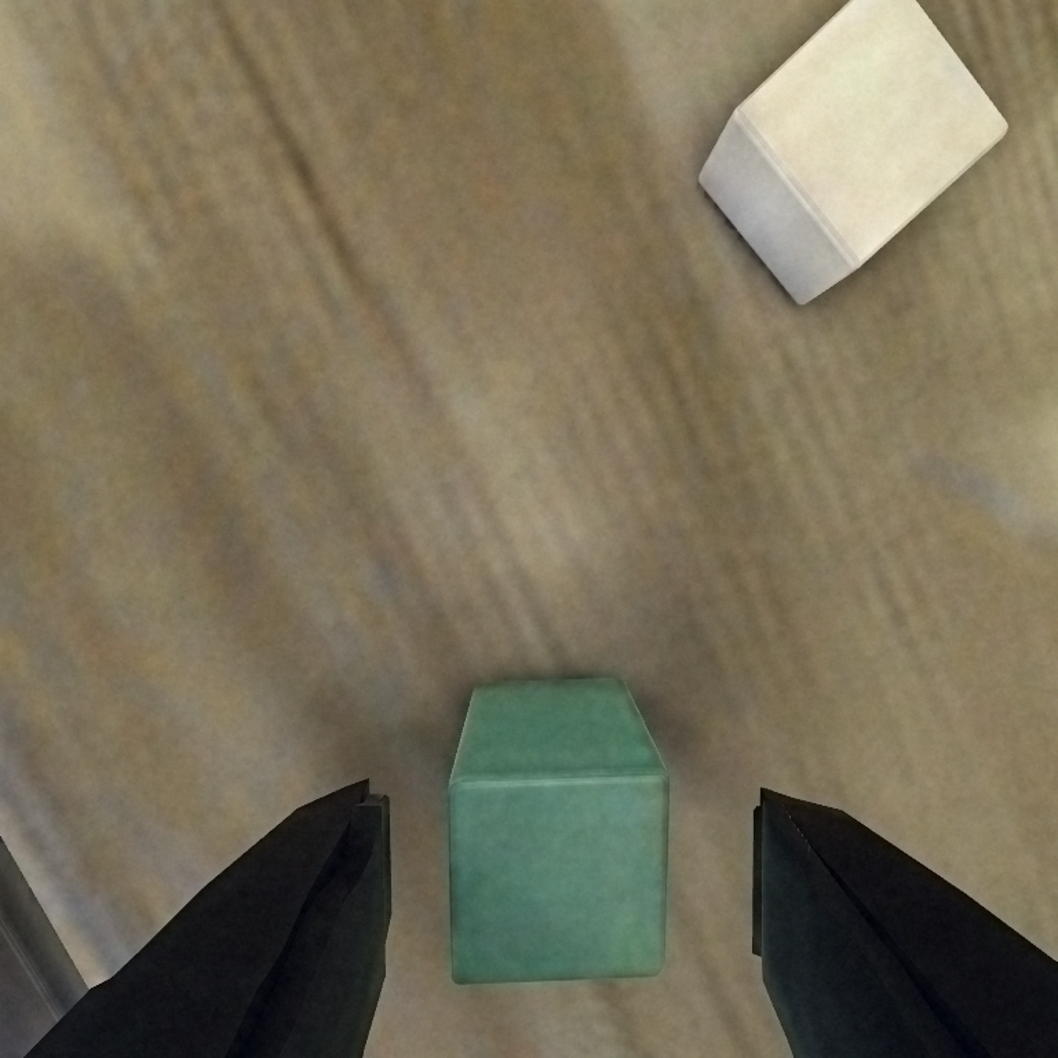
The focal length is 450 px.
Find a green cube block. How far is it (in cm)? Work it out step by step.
Pixel: (558, 889)
Endpoints: (447, 832), (667, 828)
Size in the image = √((667 - 447)² + (832 - 828)²) = 220 px
Real size ≈ 2.9 cm
Distance from the camera = focal length · real size / size in the image = 450 · 2.9 / 220 = 5.9 cm
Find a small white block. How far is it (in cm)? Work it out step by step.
Pixel: (779, 174)
Endpoints: (779, 67), (914, 216)
Size in the image = √((914 - 779)² + (216 - 67)²) = 201 px
Real size ≈ 2.9 cm
Distance from the camera = focal length · real size / size in the image = 450 · 2.9 / 201 = 6.5 cm
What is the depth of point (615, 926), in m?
0.061
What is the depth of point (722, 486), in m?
0.086
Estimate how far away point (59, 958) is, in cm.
9.2
